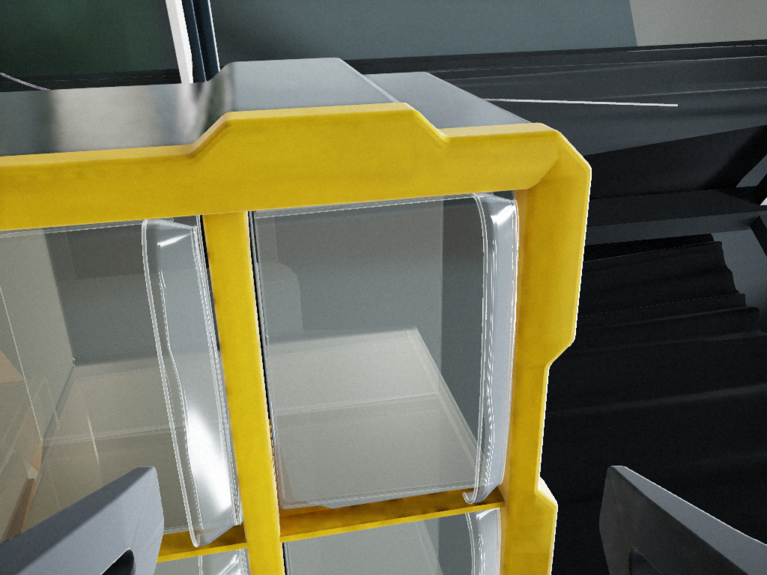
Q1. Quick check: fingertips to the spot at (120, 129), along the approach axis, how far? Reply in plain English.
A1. Around 115 mm to go.

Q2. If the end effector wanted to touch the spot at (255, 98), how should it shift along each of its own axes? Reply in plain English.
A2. In the end effector's own frame, reaching the spot at (255, 98) takes a move of 39 mm to the left, 53 mm up and 118 mm forward.

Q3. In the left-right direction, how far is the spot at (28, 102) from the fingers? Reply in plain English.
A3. Looks like 135 mm to the left.

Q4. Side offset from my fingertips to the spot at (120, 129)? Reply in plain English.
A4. 81 mm to the left to line up with the spot at (120, 129).

